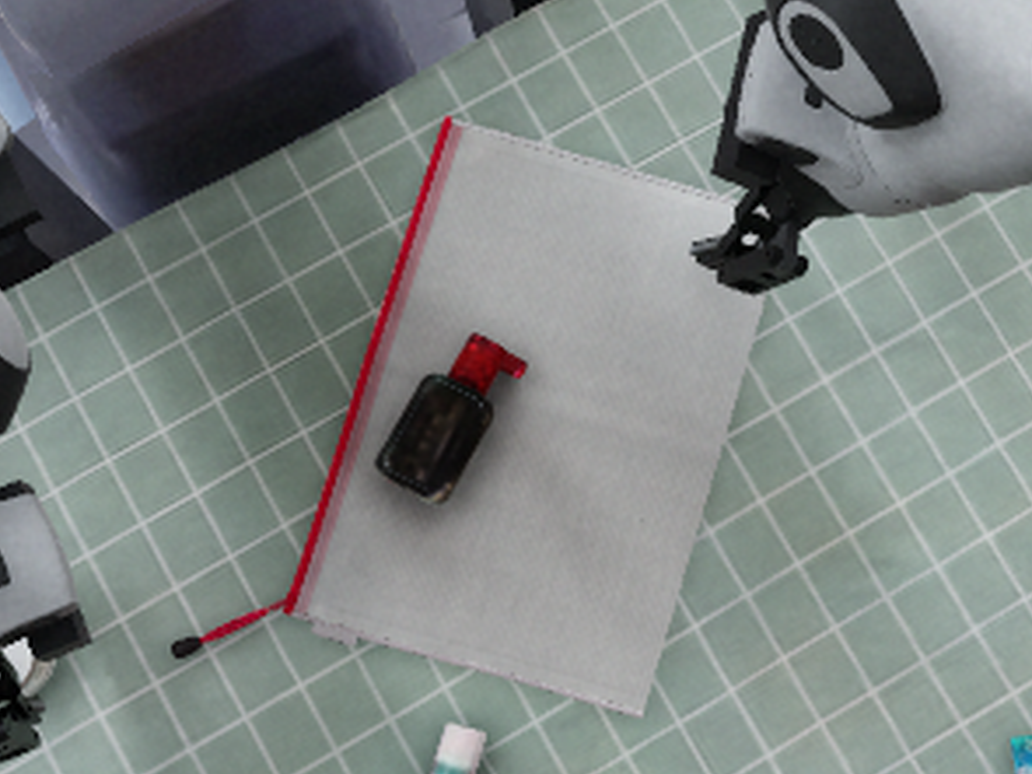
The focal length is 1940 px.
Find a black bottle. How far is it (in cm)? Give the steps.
Position in the image: (463, 422)
Edge pixels: (406, 491), (466, 385)
Span in the image = sqrt((466 - 406)**2 + (491 - 385)**2) = 122 px
Actual span ~ 7.7 cm
Depth = focal length * actual span / span in the image = 1940 * 7.7 / 122 = 122.4 cm
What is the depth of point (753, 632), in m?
1.24
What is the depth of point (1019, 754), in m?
1.20
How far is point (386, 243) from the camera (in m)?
1.29
